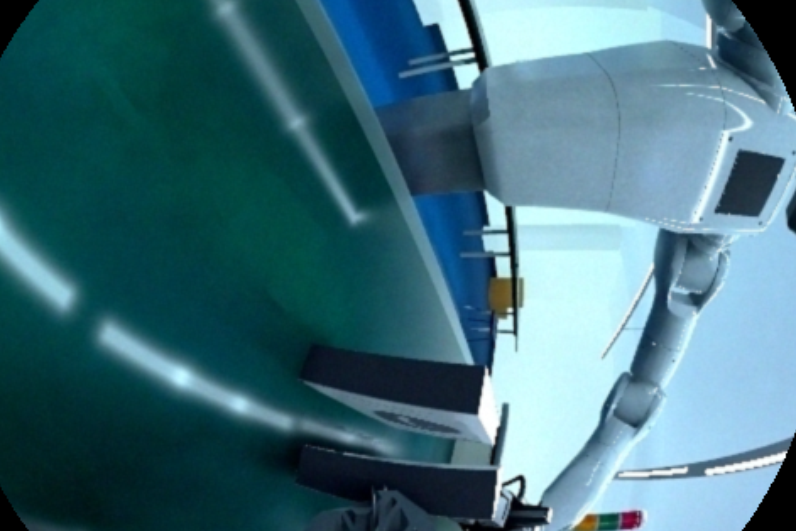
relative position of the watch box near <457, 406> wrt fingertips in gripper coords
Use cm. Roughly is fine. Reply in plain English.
Estimate: 4 cm to the right, 4 cm up and 1 cm forward.
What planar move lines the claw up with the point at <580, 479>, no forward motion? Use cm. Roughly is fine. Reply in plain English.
It needs 29 cm to the right and 20 cm down.
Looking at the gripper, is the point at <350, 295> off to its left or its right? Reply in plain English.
Confirmed: left.
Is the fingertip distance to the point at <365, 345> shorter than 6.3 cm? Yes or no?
No
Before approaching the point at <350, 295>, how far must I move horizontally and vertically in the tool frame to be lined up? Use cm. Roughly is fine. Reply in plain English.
To line the gripper up with the point at <350, 295> in its own frame, it should move 2 cm to the left and 8 cm up.
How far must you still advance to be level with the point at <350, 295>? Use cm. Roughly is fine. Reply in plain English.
I'd say 9 cm.
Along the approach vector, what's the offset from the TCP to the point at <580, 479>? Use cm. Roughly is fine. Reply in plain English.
20 cm.
